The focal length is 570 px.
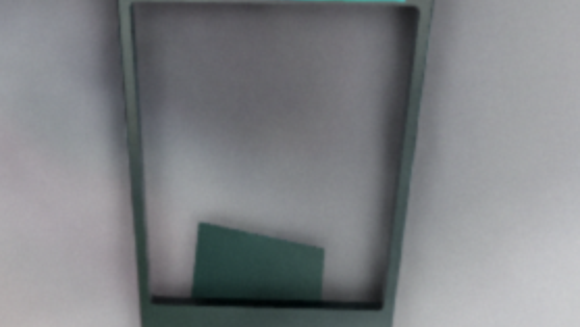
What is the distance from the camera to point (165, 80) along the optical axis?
145mm

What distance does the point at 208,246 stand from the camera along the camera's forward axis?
16.3 cm

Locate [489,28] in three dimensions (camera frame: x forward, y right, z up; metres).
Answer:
(0.143, 0.048, 0.033)

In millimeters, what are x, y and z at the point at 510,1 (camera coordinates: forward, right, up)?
(141, 52, 39)

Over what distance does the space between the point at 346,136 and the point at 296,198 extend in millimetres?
22

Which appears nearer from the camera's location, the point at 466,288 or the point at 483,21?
the point at 483,21

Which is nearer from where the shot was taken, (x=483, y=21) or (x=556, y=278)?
(x=483, y=21)

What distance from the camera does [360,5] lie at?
139 mm

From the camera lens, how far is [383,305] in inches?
6.63

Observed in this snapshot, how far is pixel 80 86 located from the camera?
0.145m

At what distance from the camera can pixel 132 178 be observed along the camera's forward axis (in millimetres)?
149

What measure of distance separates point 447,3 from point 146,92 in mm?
78

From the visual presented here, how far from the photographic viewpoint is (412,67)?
0.140 meters

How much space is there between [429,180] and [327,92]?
3.8 cm

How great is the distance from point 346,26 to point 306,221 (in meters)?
0.055

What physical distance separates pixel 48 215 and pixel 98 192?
1.7cm

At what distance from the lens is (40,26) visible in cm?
13.8

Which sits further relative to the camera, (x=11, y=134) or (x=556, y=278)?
(x=556, y=278)

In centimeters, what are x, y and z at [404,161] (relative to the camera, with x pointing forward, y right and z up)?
(15.0, 2.9, 0.1)

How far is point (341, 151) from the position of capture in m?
0.154

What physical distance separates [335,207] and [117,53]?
0.071m
